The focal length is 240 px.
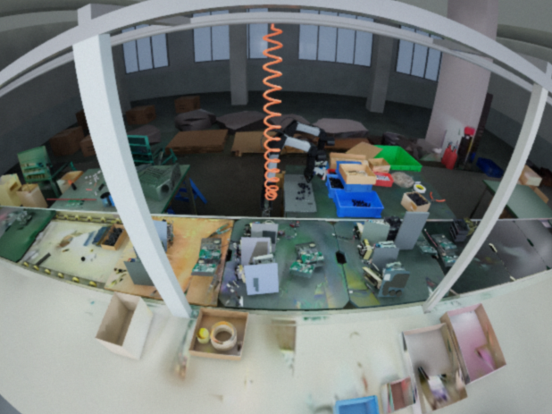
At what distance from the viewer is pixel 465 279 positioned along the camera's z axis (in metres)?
1.072

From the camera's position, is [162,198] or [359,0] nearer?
[359,0]

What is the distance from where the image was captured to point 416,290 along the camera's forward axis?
105.5cm

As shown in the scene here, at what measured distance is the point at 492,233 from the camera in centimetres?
136.1

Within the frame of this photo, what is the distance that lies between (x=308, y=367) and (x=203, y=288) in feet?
1.958

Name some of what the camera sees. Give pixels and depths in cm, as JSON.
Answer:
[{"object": "circuit board module", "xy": [386, 285], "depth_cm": 100.4}]

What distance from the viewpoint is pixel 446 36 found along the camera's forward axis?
31.4cm

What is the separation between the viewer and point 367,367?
78.1 cm

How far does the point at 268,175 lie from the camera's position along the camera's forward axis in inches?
60.06

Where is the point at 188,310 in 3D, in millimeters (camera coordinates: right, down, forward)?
(-375, 444, 935)

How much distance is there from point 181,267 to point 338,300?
0.792m

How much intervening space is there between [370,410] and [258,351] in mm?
494

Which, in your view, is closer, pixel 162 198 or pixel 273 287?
pixel 273 287

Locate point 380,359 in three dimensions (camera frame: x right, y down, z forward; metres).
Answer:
(0.427, 0.621, 0.803)

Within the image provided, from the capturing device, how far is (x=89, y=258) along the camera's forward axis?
123.0 centimetres

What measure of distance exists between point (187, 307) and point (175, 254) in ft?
1.283

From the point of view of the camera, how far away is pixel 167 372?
739 mm
